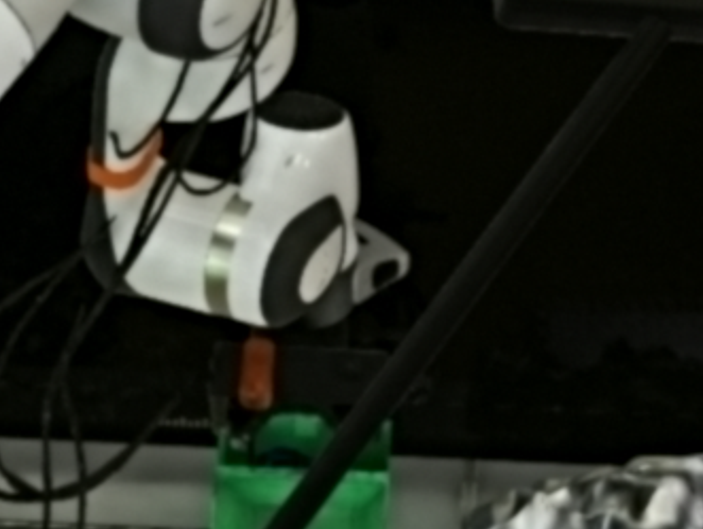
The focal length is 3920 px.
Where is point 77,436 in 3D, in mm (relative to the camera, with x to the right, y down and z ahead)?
(-173, 109, 2488)

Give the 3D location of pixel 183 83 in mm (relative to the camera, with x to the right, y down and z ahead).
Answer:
(-114, -123, 2687)

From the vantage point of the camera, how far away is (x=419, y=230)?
10.173 feet

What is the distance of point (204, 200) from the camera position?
9.406ft

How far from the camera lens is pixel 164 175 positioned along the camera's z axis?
8.352 feet

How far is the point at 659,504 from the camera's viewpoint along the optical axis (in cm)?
300.1

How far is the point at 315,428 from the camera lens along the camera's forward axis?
315.6cm

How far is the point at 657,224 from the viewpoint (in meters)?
3.09

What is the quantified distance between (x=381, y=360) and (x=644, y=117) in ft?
0.98

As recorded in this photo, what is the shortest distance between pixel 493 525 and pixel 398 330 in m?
0.17

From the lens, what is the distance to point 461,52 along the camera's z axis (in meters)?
3.05

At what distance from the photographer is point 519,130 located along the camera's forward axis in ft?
10.06

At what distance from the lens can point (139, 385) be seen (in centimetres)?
316.1

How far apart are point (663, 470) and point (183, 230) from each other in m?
0.45

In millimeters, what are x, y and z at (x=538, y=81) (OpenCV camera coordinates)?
(145, -142, 3052)
